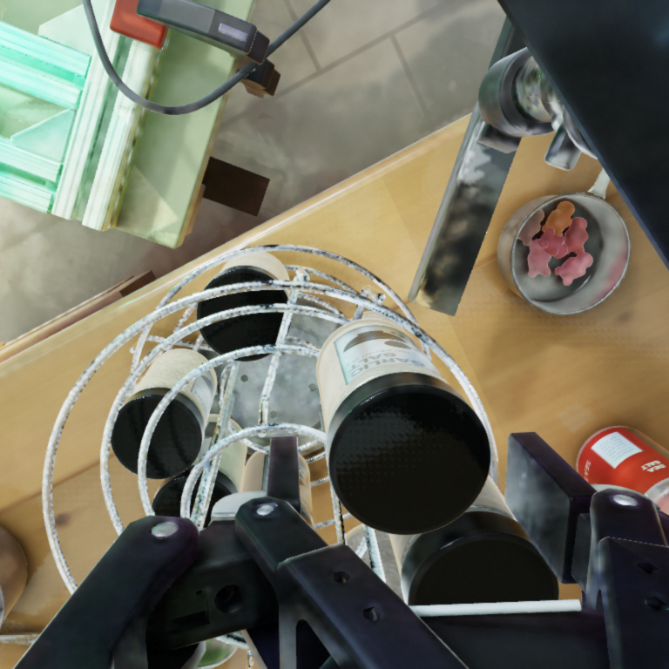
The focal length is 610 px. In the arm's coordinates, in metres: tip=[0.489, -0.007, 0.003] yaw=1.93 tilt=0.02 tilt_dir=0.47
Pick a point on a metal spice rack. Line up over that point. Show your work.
Metal spice rack: pixel (278, 391)
Going straight down, the gripper lands at: (393, 446)
Offset right in the picture ≈ -0.037 m
Offset up in the picture ≈ -0.054 m (measured in the arm's xy plane; from this camera angle, the point appears above the landing spot)
Picture right, in the arm's axes = (cos(yaw), sin(yaw)) = (cos(1.93), sin(1.93)) = (-0.352, 0.936)
Picture up, in the arm's axes = (-sin(yaw), cos(yaw)) = (-0.936, -0.352)
Move = offset right × picture right + offset up × picture up = -0.037 × (-0.352, 0.936) + (-0.054) × (-0.936, -0.352) = (0.064, -0.016) m
Target = tip + move = (0.489, -0.007) + (0.064, -0.016) = (0.553, -0.023) m
Length of the move = √(0.064² + (-0.016)²) = 0.066 m
Lined up before the move (within 0.02 m)? 0.066 ≥ 0.02, so no
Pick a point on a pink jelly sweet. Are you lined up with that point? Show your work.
Pink jelly sweet: pixel (541, 266)
Going straight down, the gripper lands at: (393, 446)
Offset right in the picture ≈ 0.128 m
Offset up in the picture ≈ 0.025 m
Picture right, in the arm's axes = (cos(yaw), sin(yaw)) = (cos(1.93), sin(1.93)) = (-0.352, 0.936)
Picture up, in the arm's axes = (-sin(yaw), cos(yaw)) = (-0.936, -0.352)
Move = offset right × picture right + offset up × picture up = 0.128 × (-0.352, 0.936) + 0.025 × (-0.936, -0.352) = (-0.068, 0.111) m
Target = tip + move = (0.489, -0.007) + (-0.068, 0.111) = (0.421, 0.104) m
Length of the move = √((-0.068)² + 0.111²) = 0.130 m
Lined up (within 0.02 m)? 0.130 ≥ 0.02, so no
